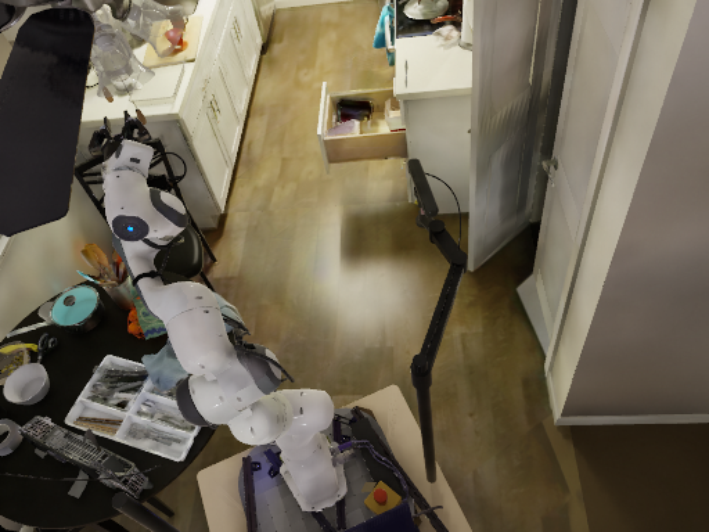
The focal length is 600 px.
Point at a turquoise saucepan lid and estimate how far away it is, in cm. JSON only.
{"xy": [83, 297], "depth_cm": 241.5}
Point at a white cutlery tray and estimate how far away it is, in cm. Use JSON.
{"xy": [177, 453], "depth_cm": 205.7}
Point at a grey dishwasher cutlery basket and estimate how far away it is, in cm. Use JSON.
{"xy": [72, 449], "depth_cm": 202.6}
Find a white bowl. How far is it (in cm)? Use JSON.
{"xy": [21, 389], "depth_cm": 229.1}
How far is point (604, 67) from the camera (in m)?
1.815
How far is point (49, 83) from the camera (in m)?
0.974
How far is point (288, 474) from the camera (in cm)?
171.4
